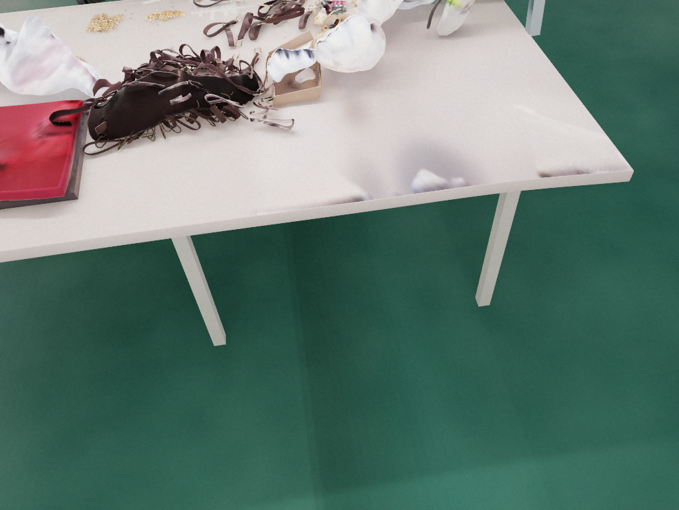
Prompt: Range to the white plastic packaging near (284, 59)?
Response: approx. 5.6 feet

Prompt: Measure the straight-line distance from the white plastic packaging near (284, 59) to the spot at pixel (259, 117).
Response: approx. 0.7 feet

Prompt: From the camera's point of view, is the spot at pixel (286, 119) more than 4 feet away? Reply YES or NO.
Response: YES

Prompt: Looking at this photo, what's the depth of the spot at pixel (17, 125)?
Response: approx. 5.4 feet

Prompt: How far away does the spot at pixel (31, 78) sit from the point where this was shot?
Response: approx. 5.6 feet

